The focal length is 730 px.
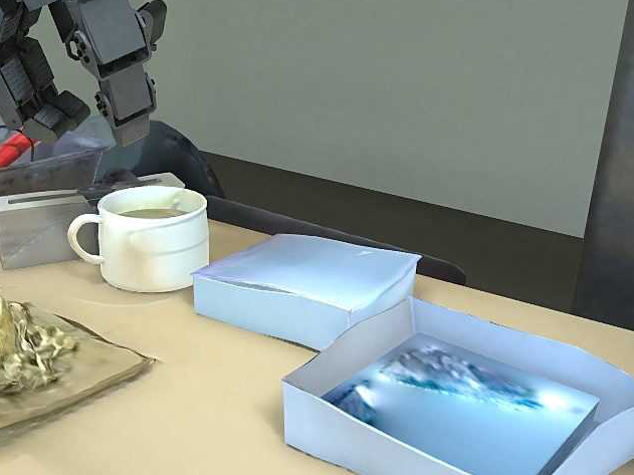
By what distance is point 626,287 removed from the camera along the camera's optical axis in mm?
654

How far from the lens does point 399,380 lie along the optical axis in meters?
0.41

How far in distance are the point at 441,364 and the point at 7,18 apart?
35.2cm

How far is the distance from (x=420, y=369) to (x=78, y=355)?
21.1cm

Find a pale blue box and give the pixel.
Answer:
(334,288)

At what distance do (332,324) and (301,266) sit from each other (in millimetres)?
76

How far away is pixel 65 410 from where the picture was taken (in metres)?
0.40

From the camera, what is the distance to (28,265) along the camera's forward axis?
1.932 ft

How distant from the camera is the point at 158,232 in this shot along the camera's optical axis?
53.7cm

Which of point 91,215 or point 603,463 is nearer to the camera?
point 603,463

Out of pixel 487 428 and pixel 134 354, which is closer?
pixel 487 428

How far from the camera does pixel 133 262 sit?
54.3cm

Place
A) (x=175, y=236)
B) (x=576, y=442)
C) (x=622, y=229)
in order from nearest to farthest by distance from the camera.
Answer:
(x=576, y=442) < (x=175, y=236) < (x=622, y=229)

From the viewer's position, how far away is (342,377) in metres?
0.42

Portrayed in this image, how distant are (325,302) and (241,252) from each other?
0.409ft

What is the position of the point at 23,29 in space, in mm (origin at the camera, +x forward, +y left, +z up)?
(500, 206, 146)

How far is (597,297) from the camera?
2.198 feet

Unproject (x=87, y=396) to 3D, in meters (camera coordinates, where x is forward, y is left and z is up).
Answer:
(0.418, 0.135, -0.093)
